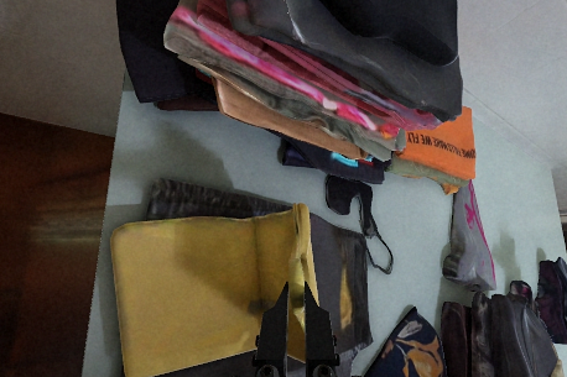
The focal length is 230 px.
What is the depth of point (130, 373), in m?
0.191
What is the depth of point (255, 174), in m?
0.305
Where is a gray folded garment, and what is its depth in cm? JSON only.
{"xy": [466, 219], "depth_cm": 56.7}
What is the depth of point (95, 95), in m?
0.632
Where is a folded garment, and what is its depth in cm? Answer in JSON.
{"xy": [203, 43], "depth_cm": 18.3}
